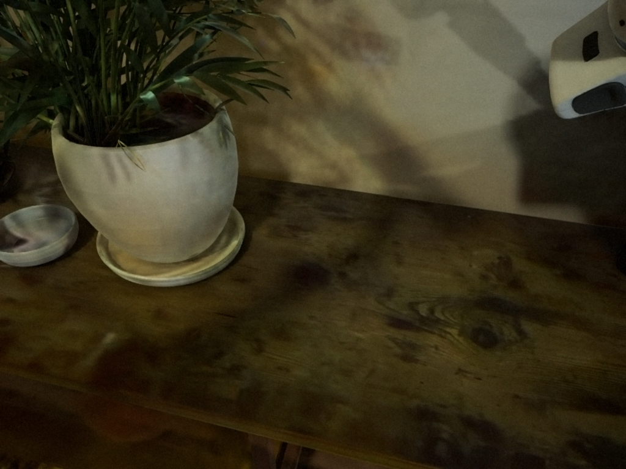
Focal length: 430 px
Input: Find the distance between the small white bowl at (24, 235) and the camera. (Unit: cm) Digits only.
Output: 51.1
Input: Depth-wise, the green potted plant at (170, 156) or the point at (164, 320): which comes first?
Output: green potted plant at (170, 156)
Input: Which one's further back, the point at (620, 301) or the point at (575, 376)?
Output: point at (620, 301)
Input: What's the distance from my viewpoint to the point at (169, 66) (cm)? Digits only.
Output: 32.9
